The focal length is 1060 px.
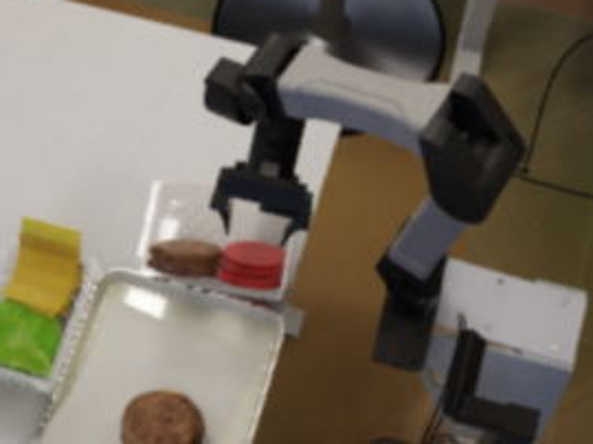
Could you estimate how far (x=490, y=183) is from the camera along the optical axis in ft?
3.499

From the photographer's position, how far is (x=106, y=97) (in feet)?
5.021

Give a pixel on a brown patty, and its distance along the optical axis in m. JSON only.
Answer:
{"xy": [161, 420], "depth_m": 1.255}

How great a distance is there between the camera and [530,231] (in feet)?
7.846

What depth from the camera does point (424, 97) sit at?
3.471ft

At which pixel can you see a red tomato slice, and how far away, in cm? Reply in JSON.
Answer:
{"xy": [264, 251], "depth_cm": 140.2}

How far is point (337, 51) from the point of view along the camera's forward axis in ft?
8.310

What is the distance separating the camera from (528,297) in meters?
1.456

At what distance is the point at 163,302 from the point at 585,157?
1.398 m

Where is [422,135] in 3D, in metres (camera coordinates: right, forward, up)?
(0.121, 1.026, 0.083)

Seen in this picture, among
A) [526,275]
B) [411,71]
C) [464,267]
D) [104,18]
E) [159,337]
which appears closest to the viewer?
[159,337]

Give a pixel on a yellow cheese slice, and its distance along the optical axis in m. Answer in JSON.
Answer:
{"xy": [36, 251], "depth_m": 1.360}

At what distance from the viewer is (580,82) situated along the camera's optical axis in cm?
257.2

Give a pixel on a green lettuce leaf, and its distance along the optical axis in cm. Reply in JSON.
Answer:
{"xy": [20, 322], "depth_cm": 133.5}

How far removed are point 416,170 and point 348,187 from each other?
16.4cm

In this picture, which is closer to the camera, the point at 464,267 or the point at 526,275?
the point at 464,267

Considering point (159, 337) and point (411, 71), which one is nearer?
point (159, 337)

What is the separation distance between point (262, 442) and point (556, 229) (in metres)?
0.820

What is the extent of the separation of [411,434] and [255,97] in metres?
1.205

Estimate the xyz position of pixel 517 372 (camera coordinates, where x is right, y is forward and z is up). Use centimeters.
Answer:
(30.0, 144.1, -20.4)

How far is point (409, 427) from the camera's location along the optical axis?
218.1 cm

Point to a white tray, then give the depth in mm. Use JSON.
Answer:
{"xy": [236, 438], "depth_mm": 1318}
